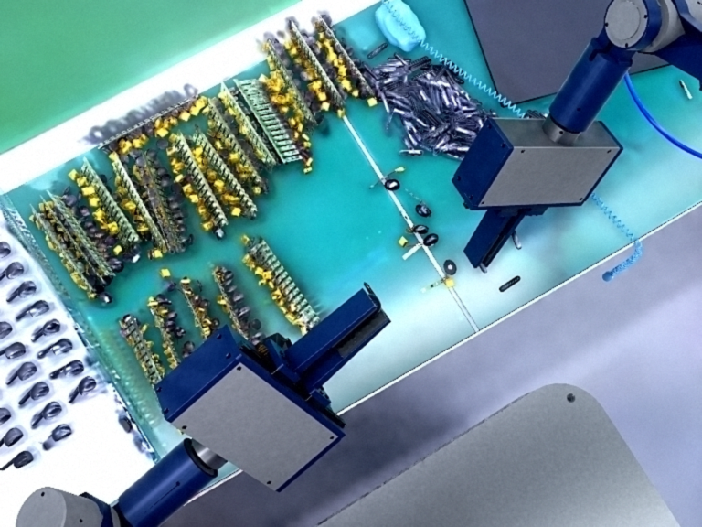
Of the circuit strip near 208,196 and the spot at 633,403, which lies nearer to the camera?
Answer: The circuit strip near 208,196
Check whether the distance from the camera to the spot at 351,101 is below 0.5 m.
Answer: No
Distance of the spot at 633,403 relative to the circuit strip near 208,196? A rough figure will do.
Answer: ~1.0 m
How far into the scene is the spot at 489,358, counting from the camera? A rough figure will do.
Answer: ~1.8 m
Along the viewing direction, how far away is the spot at 670,396? A rough figure will do.
Answer: ~1.8 m
Which one is deeper in the image, the spot at 435,420 or the spot at 352,267?
Answer: The spot at 435,420
